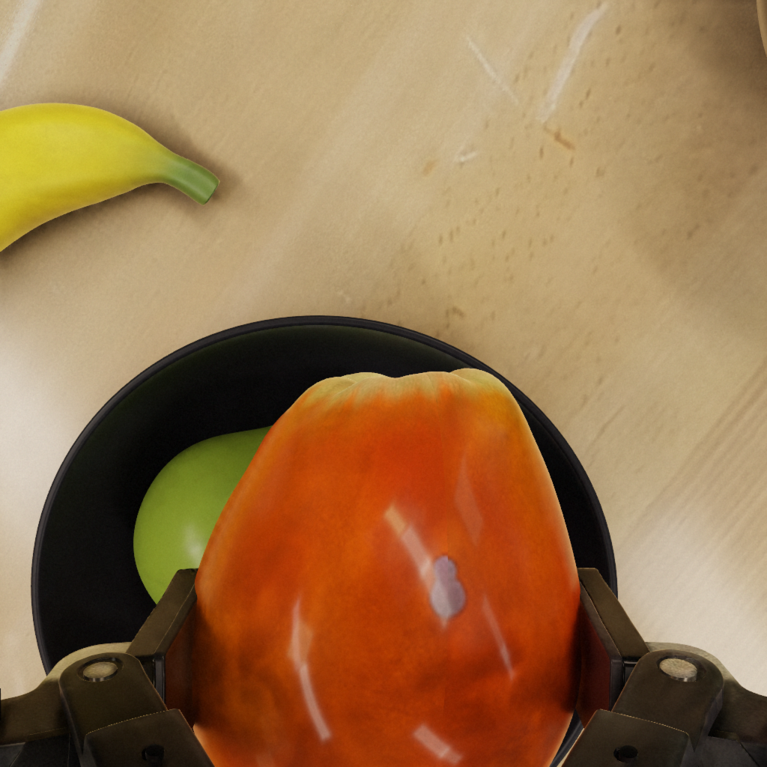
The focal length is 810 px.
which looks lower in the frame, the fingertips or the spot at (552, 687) The spot at (552, 687).
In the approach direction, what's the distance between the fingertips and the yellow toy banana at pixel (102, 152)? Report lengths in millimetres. 97 millimetres.
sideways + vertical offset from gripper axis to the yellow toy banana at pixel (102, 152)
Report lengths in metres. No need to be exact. Left by 0.09 metres, up by 0.10 metres.
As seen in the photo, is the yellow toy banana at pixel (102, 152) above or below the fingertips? Above.
